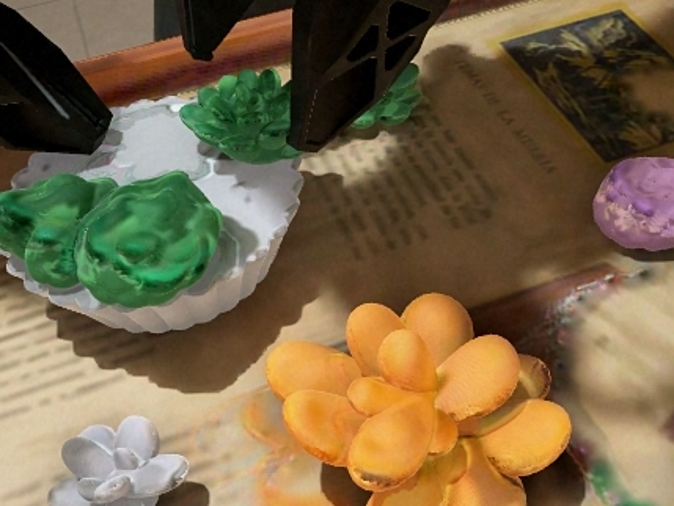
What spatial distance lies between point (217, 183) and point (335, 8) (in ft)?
0.18

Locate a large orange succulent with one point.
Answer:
[470,396]

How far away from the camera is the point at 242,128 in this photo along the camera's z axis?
18.0 cm

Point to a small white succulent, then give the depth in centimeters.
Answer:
[126, 489], 14.7 centimeters

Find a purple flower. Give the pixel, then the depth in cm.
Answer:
[629, 200], 18.0 cm

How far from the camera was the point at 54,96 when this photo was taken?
0.18 m

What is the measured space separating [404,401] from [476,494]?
21mm

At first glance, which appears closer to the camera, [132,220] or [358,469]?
[358,469]

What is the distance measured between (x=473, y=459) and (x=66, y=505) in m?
0.07

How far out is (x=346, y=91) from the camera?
0.17 metres

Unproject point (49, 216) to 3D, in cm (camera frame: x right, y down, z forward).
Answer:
(-5.6, -0.7, 16.2)

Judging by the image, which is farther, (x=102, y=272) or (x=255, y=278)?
(x=255, y=278)

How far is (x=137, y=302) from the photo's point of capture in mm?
155

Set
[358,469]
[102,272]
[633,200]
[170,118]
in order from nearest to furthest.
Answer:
1. [358,469]
2. [102,272]
3. [633,200]
4. [170,118]

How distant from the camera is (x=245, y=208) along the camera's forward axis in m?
0.18

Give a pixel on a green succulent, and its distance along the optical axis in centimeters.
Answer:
[260,131], 17.8 centimeters

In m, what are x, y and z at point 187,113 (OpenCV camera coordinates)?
(-0.034, -0.032, 0.186)

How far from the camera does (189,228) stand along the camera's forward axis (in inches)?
6.25

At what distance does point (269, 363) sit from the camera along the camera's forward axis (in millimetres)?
158

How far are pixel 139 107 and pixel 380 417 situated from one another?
110 millimetres

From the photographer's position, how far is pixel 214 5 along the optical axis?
0.19 metres
